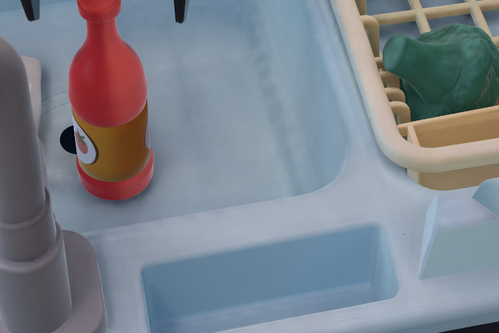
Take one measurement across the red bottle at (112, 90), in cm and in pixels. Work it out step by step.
Actual span ≈ 3.2 cm
Opposite edges: (68, 95), (147, 87)
Span in pixels = √((147 - 68)² + (95 - 87)²) = 79 px
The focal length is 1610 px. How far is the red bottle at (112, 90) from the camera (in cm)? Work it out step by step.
Distance = focal length × actual span / span in pixels = 1610 × 3.2 / 79 = 65.2 cm
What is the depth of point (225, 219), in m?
0.618
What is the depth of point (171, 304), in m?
0.624
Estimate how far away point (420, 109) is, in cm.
67.0
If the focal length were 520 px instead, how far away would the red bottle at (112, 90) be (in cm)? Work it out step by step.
Distance = focal length × actual span / span in pixels = 520 × 3.2 / 79 = 21.1 cm
